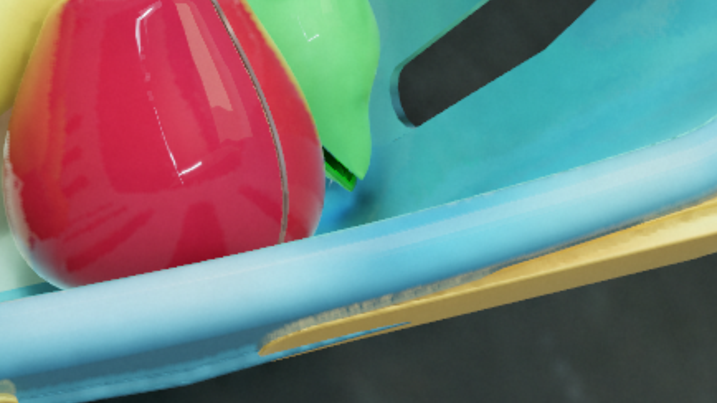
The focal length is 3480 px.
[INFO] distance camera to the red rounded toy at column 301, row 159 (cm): 57
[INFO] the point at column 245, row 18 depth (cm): 57
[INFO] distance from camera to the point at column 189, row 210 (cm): 56
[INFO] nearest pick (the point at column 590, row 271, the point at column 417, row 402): point at column 590, row 271
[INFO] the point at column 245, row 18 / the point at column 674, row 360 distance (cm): 12
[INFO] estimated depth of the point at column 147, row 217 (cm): 56
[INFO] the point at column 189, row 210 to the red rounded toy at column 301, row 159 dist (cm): 2
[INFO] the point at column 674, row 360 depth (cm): 64
